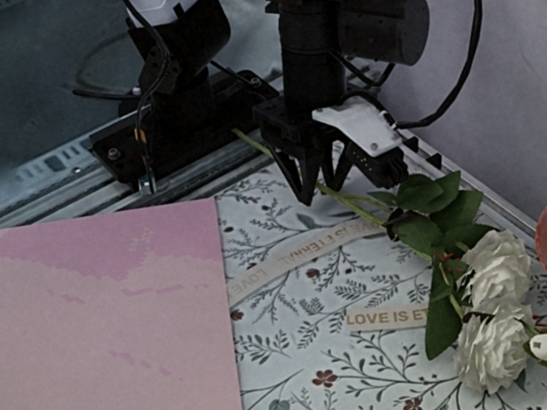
i need the depth for the white peony spray located at (503, 334)
(Unit: mm)
716 millimeters

Along the viewing direction, how far away is the cream ribbon located at (366, 228)? (Unit: mm)
875 millimeters

Could you figure out which of the spot at (107, 57) and the spot at (540, 364) is farther away?
The spot at (107, 57)

depth of the spot at (166, 61)
(Unit: mm)
775 millimeters

Checking: how far is the spot at (252, 100) from my camera right now? (Unit: mm)
995 millimeters

Is distance camera to the spot at (392, 57) smaller than 1000 millimeters?
Yes

